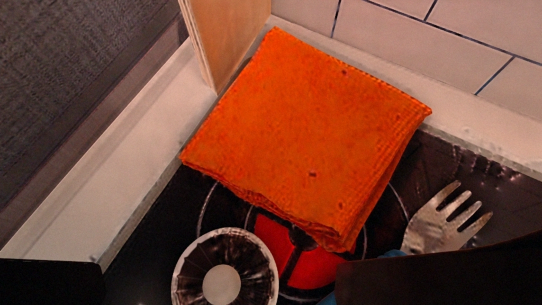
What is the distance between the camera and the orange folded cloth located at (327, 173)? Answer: 6.3 inches
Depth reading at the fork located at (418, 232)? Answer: 6.1 inches
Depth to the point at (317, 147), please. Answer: 6.5 inches
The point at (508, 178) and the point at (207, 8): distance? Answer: 7.1 inches
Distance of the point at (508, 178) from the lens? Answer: 6.7 inches
